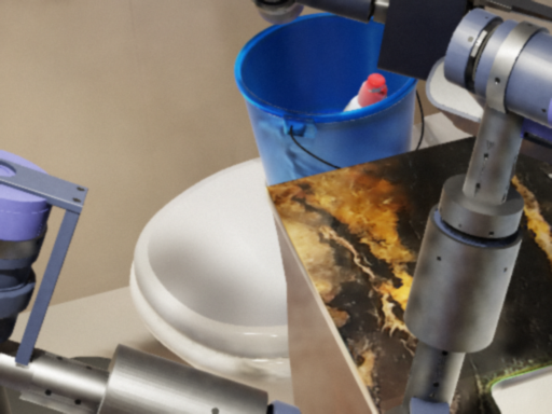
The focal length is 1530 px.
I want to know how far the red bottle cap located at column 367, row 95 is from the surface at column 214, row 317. 0.37 meters
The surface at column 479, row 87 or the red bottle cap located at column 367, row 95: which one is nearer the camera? the surface at column 479, row 87
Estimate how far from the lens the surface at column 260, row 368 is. 2.10 meters
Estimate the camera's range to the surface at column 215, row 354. 2.12 meters
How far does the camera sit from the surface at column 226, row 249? 2.23 meters
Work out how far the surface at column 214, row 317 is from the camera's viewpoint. 2.12 meters
